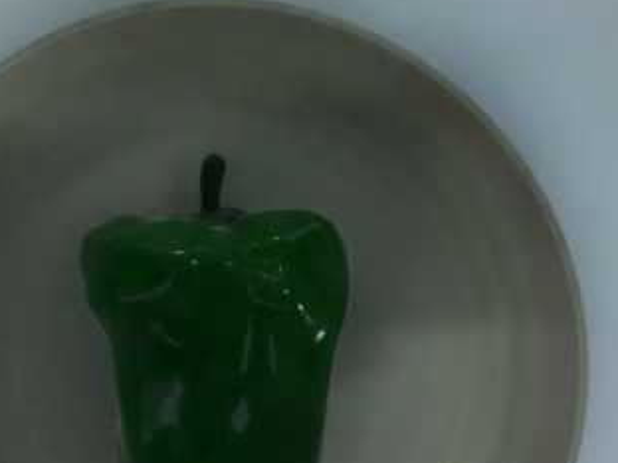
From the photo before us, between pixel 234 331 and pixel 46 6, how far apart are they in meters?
0.134

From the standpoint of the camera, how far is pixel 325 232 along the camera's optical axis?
10.9 cm

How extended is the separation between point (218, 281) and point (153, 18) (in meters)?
0.084

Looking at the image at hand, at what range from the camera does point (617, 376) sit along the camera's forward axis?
7.87 inches

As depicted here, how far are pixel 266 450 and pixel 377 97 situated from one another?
0.109 metres

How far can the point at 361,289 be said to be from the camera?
17.4cm

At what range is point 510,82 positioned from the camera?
189 mm

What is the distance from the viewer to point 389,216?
175 mm

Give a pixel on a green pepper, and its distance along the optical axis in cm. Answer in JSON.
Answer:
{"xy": [203, 434], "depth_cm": 11.1}

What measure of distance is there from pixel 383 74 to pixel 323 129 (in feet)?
0.080

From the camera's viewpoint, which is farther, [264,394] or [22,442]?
[22,442]

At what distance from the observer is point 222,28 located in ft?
0.477

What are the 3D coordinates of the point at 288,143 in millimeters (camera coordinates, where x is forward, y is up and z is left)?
(167, 29, 9)

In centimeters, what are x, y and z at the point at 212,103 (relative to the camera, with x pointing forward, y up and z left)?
(16.0, 4.2, 3.3)

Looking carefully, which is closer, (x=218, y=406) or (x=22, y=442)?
(x=218, y=406)

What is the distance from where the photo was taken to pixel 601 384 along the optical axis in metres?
0.199

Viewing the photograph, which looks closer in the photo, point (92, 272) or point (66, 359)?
point (92, 272)

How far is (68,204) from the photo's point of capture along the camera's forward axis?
0.498 ft
